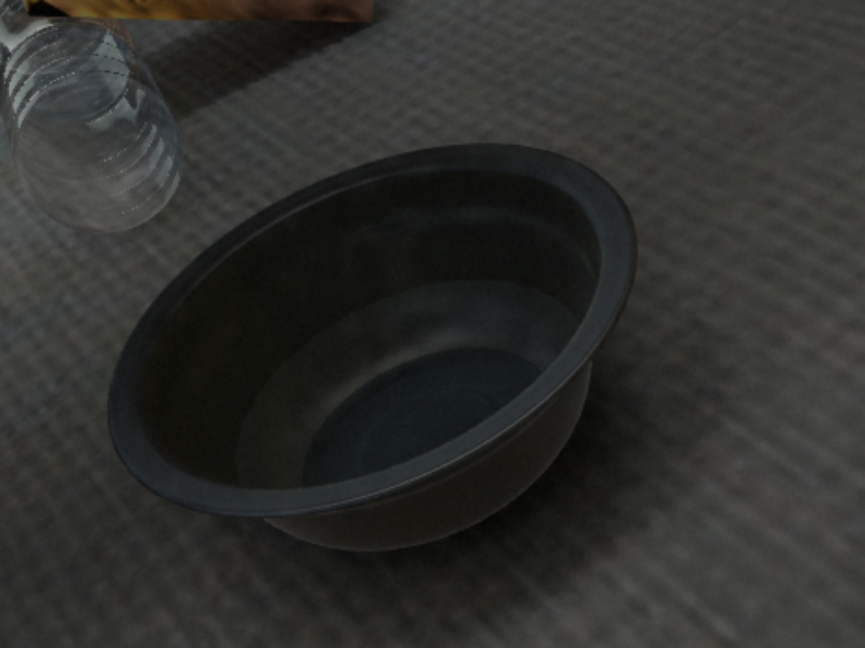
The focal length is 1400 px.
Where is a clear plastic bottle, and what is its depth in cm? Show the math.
Pixel: (130, 156)
Endpoints: (3, 119), (137, 53)
Span in pixels = √((137 - 3)² + (119 - 53)²) = 149 px
Actual span ≈ 5.5 cm
Distance from the camera = focal length × actual span / span in pixels = 1400 × 5.5 / 149 = 51.7 cm
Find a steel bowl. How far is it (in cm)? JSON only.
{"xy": [413, 320], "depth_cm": 39.8}
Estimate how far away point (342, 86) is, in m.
0.537
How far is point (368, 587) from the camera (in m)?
0.341
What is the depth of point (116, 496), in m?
0.397
